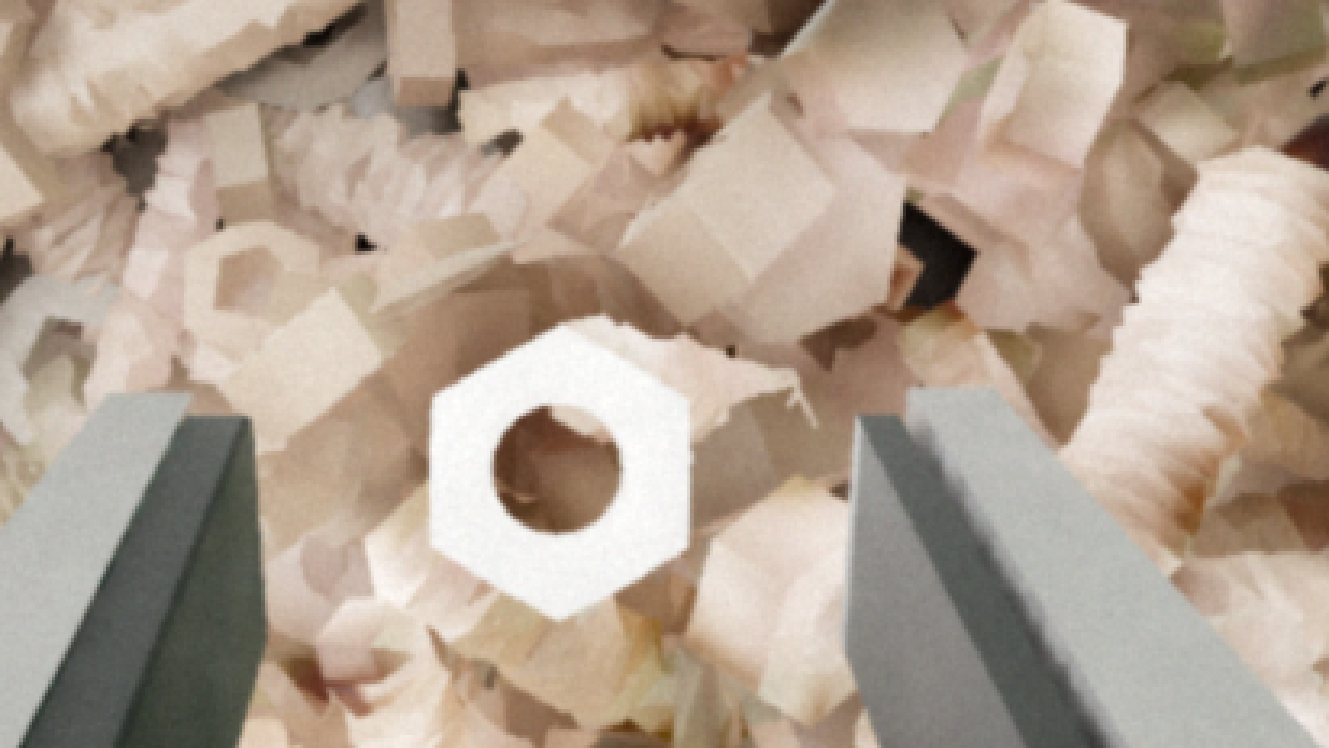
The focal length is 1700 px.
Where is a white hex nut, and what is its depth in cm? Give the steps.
Pixel: (614, 540)
Endpoints: (559, 325), (559, 621)
Size in pixels = 621 − 325 = 296 px
Physical size ≈ 1.5 cm
Depth = focal length × physical size ÷ size in pixels = 1700 × 1.5 ÷ 296 = 8.6 cm
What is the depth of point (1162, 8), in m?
0.120
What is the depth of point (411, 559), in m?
0.105
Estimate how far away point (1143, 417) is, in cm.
10.1
